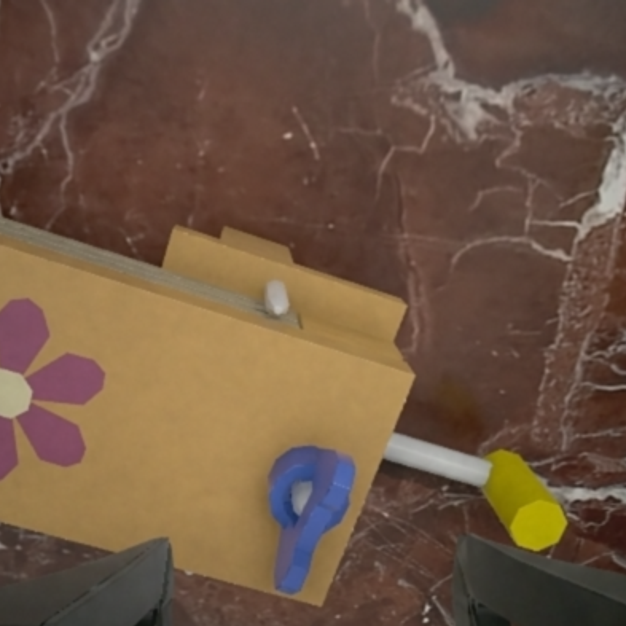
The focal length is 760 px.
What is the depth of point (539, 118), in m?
0.258
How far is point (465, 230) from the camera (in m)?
0.269
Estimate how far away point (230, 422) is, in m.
0.205
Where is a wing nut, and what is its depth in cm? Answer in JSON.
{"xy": [340, 475], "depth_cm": 17.8}
